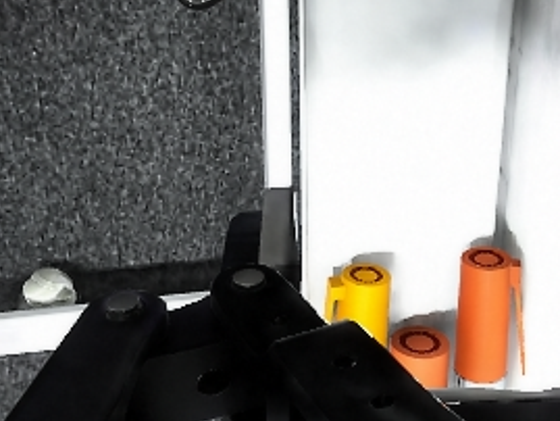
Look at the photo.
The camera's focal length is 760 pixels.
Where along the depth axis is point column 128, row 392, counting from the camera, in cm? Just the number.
10.1

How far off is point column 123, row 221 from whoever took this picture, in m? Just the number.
1.060

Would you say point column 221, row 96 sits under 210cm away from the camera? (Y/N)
Y

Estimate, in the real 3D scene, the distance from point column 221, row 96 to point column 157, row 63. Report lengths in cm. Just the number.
9.4

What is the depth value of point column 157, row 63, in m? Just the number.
0.981

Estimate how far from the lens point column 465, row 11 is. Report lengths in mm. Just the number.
215

